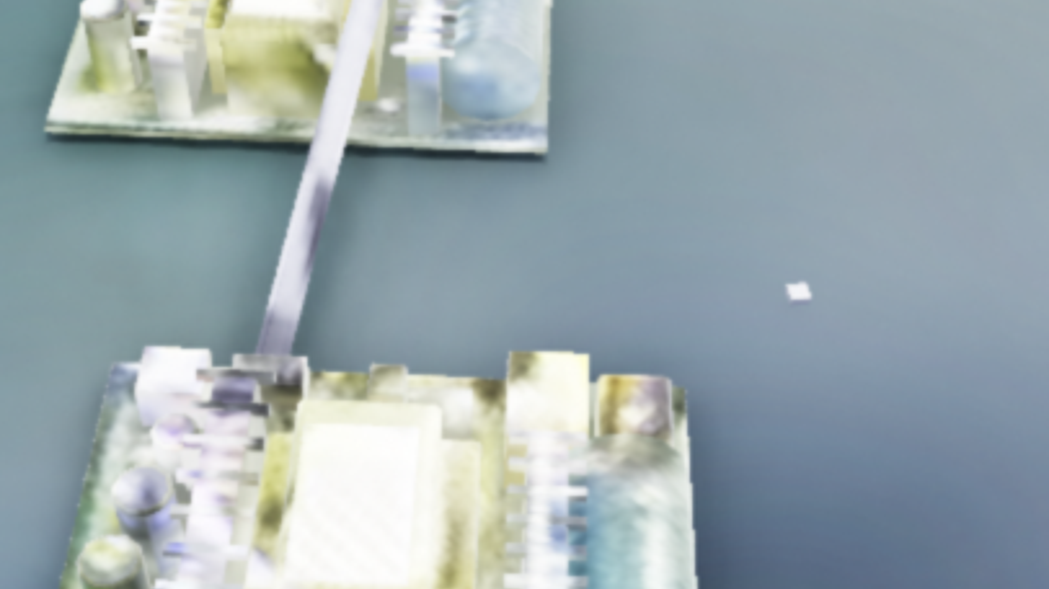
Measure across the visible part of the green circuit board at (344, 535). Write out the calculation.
Physical span ≈ 10.5 cm
Opposite edges: (75, 522), (694, 553)
Span in the image = √((694 - 75)² + (553 - 522)²) = 620 px
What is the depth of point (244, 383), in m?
0.267
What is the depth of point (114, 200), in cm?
32.9
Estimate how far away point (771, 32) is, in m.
0.364
